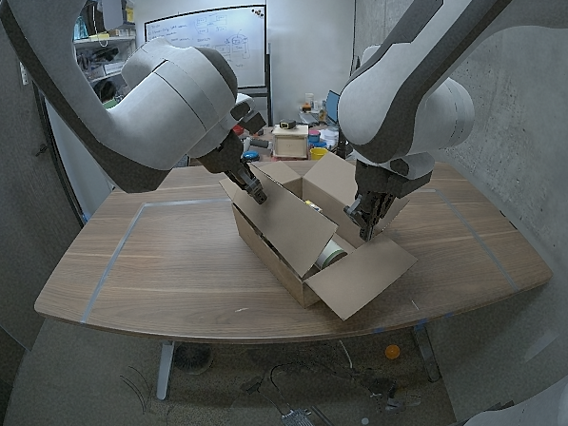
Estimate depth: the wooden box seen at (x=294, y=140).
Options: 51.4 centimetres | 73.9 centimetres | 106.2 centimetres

106.2 centimetres

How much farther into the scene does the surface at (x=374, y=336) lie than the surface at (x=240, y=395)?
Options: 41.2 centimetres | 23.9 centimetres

23.9 centimetres

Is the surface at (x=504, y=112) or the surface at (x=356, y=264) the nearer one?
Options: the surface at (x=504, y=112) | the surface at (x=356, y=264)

the surface at (x=356, y=264)

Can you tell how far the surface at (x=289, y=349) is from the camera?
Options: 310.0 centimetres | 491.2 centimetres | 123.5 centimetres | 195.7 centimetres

123.5 centimetres

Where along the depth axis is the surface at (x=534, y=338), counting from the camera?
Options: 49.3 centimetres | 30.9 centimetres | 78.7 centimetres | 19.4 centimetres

49.3 centimetres

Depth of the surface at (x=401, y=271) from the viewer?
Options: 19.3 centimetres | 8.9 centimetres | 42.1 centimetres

42.1 centimetres

